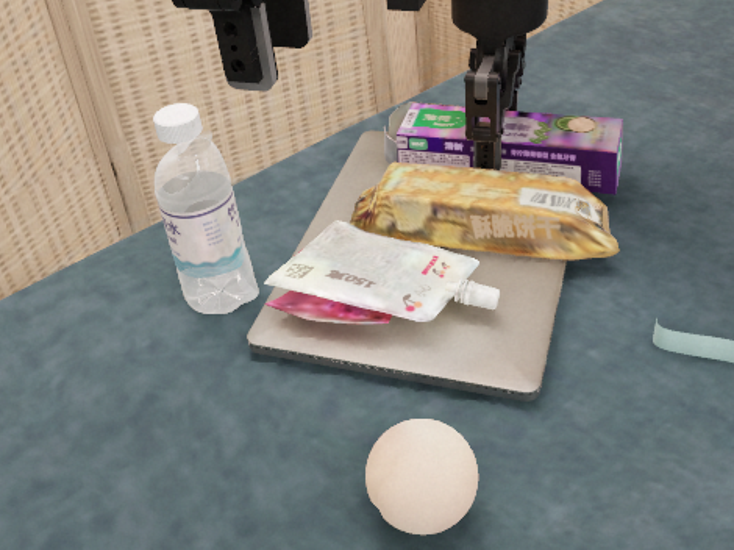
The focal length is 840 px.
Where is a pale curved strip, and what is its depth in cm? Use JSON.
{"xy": [705, 344], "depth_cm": 56.4}
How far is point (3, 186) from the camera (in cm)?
114.8
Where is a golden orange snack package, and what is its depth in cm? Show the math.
Pixel: (519, 214)
Edges: (359, 197), (608, 222)
Size in pixels = √((608 - 359)² + (222 - 197)²) = 250 px
Actual size ≈ 20.0 cm
Depth = focal length · actual size / size in pixels = 840 · 20.0 / 250 = 67.2 cm
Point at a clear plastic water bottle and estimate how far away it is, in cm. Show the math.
Pixel: (191, 233)
Edges: (167, 235), (238, 215)
Size in pixels = √((238 - 167)² + (235 - 215)²) = 74 px
Actual size ≈ 5.3 cm
Depth = focal length · actual size / size in pixels = 840 · 5.3 / 74 = 60.2 cm
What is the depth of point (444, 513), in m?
0.45
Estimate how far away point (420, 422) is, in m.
0.47
